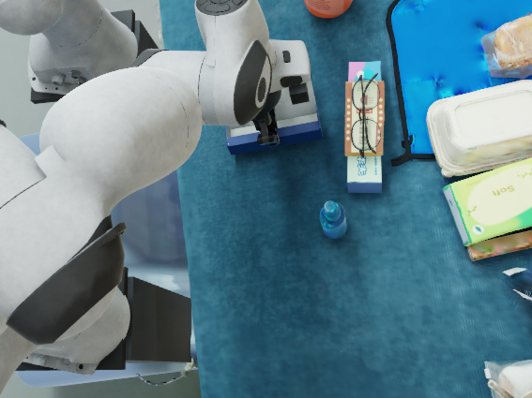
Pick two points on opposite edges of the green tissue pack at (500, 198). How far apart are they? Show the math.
Physical span ≈ 9.5 cm
Endpoints: (491, 170), (511, 231)
Apparent span = √((511 - 491)² + (231 - 170)²) = 64 px
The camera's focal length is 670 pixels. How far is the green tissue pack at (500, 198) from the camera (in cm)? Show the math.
Depth = focal length × physical span / apparent span = 670 × 9.5 / 64 = 99.5 cm
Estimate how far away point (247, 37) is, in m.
0.83
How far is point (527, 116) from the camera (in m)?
1.00
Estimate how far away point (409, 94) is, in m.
1.13
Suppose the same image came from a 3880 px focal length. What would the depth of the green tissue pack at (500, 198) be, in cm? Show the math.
Depth = focal length × physical span / apparent span = 3880 × 9.5 / 64 = 575.9 cm
